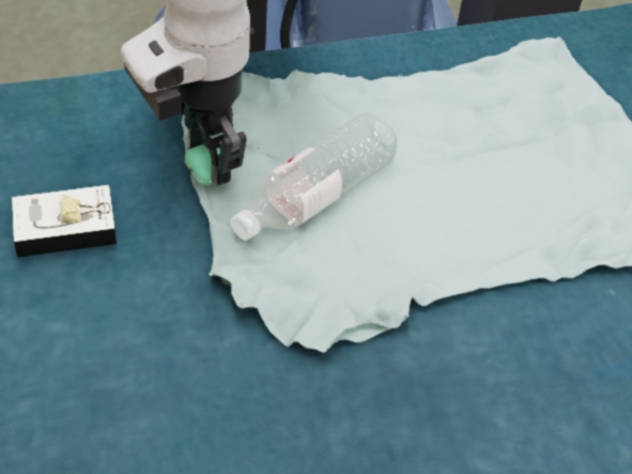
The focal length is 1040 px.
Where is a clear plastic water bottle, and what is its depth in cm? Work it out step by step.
Pixel: (326, 165)
Opposite edges: (303, 149), (337, 198)
Span in pixels = sqrt((337 - 303)^2 + (198 - 149)^2) = 60 px
Actual span: about 6.8 cm
Distance from the camera = focal length * actual span / span in pixels = 1040 * 6.8 / 60 = 117.9 cm
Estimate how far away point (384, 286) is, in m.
1.13
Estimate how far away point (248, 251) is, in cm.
115.9
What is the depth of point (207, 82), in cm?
107.5
